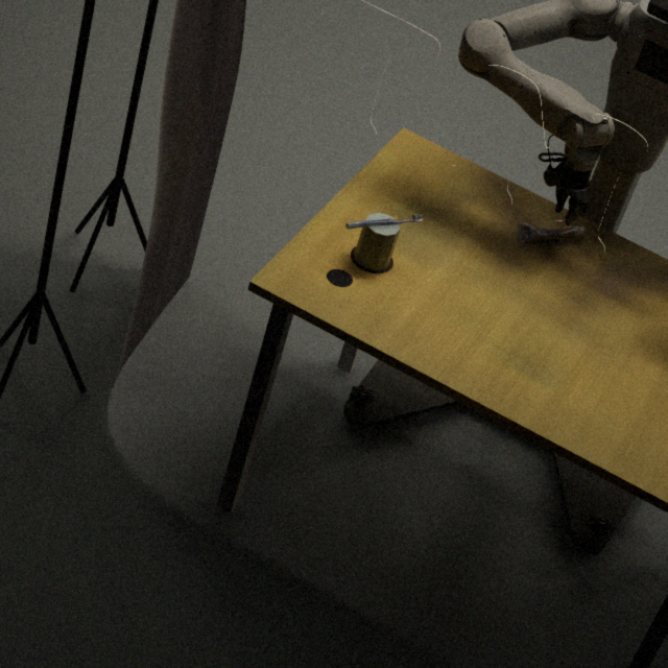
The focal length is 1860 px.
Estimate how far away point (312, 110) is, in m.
5.973
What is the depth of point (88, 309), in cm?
501.8
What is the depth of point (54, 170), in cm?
543.1
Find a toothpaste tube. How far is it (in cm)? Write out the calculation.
Position in the image: (527, 235)
Opposite edges: (519, 232), (575, 232)
Size in pixels = 575 - 519 = 56 px
Actual size ≈ 14.2 cm
Distance = focal length × actual size / size in pixels = 1860 × 14.2 / 56 = 471.6 cm
